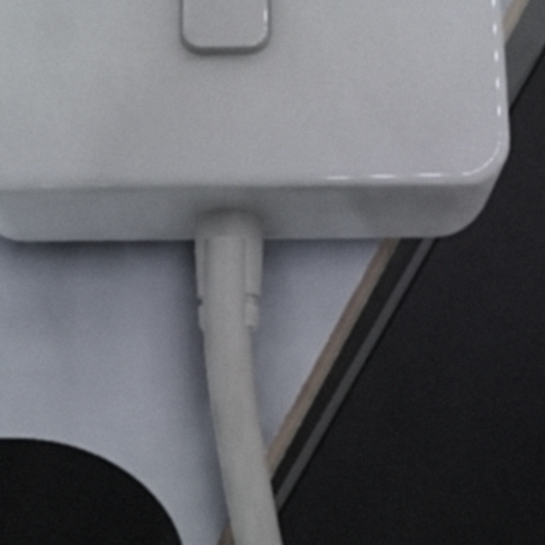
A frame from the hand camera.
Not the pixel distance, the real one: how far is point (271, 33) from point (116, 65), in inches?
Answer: 0.9 in
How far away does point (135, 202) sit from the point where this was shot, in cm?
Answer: 14.7 cm
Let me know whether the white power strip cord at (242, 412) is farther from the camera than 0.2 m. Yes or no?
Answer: No
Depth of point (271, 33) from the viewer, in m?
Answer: 0.147 m
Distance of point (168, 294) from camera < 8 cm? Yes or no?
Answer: No
